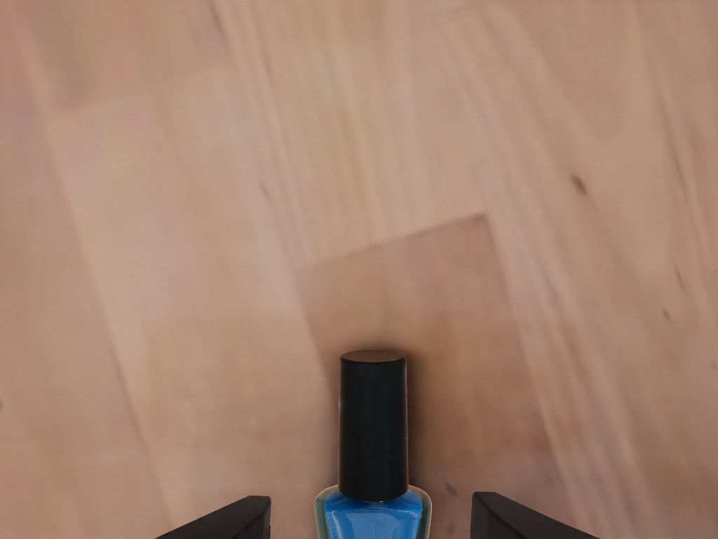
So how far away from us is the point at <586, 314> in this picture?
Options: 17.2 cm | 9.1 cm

17.2 cm

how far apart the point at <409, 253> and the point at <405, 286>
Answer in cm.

0.8 cm.

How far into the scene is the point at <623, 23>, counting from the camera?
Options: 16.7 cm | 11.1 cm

16.7 cm

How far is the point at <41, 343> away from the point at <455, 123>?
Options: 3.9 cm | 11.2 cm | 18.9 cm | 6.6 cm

11.2 cm

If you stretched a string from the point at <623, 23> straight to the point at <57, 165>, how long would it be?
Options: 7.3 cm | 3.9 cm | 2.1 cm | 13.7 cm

13.7 cm

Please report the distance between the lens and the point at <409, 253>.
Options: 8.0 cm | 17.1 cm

17.1 cm

